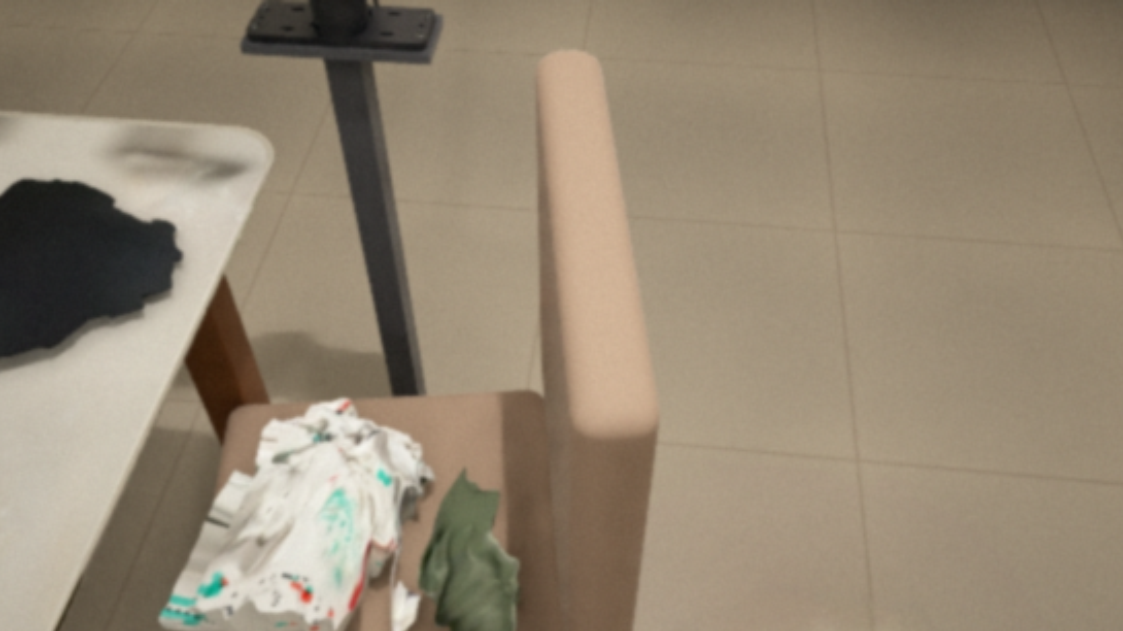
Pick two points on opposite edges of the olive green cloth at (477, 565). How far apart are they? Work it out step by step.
Actual size ≈ 10.0 cm
Edge pixels: (418, 565), (518, 565)
Size in pixels = 518 - 418 = 100 px
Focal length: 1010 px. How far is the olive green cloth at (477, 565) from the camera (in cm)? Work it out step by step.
Depth = focal length · actual size / size in pixels = 1010 · 10.0 / 100 = 101.0 cm
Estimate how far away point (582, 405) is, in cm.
64.5
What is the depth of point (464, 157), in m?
2.328
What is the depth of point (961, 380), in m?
1.883
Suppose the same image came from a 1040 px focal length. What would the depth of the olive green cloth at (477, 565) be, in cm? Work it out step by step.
Depth = focal length · actual size / size in pixels = 1040 · 10.0 / 100 = 104.0 cm
